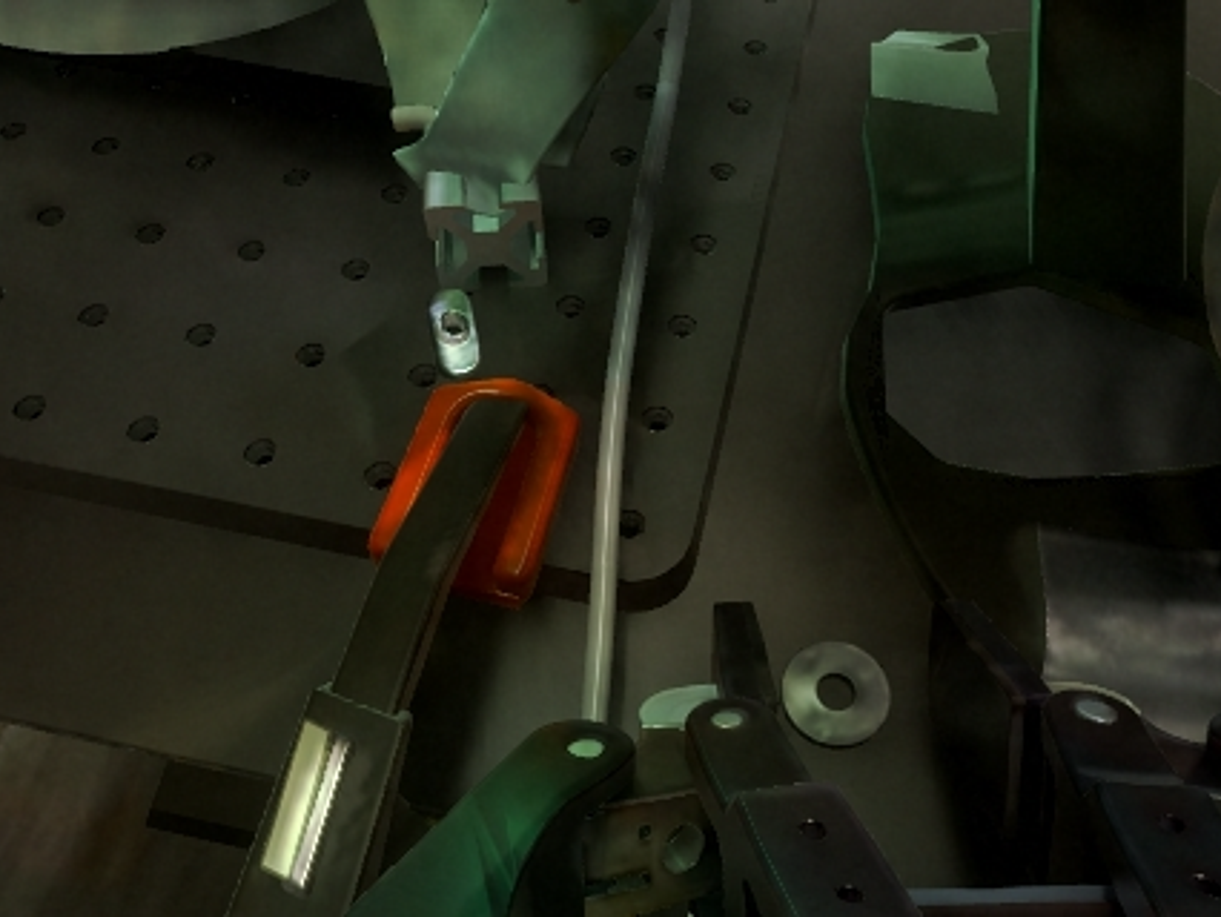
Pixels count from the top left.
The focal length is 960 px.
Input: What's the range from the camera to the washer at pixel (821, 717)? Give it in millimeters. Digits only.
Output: 174
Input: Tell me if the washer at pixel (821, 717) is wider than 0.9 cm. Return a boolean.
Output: True
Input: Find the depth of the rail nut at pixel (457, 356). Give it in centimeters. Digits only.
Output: 20.2
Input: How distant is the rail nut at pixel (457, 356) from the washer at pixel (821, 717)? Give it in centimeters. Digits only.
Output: 10.4
